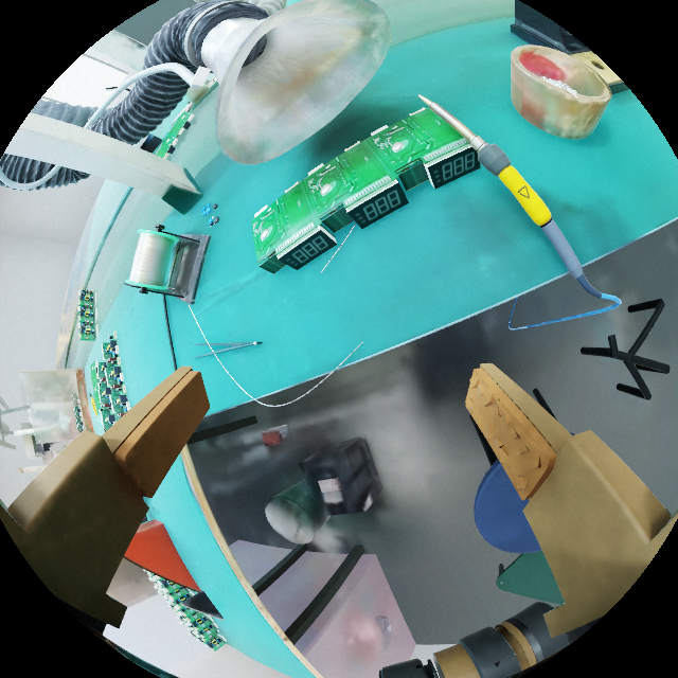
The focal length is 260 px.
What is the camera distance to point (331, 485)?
839 millimetres

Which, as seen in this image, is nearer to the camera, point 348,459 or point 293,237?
point 293,237

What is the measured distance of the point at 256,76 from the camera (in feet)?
0.519

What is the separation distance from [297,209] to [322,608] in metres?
1.171

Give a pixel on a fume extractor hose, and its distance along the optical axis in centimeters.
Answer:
(310, 71), 15.9 centimeters

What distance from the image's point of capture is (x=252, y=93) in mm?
166

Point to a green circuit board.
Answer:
(409, 144)

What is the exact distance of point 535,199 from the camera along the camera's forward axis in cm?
12.3

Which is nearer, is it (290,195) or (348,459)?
(290,195)

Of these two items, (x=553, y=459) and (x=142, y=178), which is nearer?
(x=553, y=459)

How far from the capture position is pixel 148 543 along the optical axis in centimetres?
37.6

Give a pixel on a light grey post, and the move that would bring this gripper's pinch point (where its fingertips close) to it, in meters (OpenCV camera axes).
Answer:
[113, 165], offset (-0.274, -0.226, 0.122)

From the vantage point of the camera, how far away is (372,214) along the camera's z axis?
19.2 cm

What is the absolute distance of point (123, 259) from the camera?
0.519 meters

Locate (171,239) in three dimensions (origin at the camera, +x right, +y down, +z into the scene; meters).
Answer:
(-0.206, -0.122, 0.263)

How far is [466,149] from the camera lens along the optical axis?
142 mm

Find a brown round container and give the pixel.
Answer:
(533, 110)

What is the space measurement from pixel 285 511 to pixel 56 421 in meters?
1.383

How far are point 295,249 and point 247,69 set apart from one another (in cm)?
20.9

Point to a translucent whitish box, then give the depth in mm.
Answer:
(56, 411), 828 mm

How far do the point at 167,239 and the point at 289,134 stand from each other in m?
0.187

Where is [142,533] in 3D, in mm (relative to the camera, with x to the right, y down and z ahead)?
(-465, 459, 379)
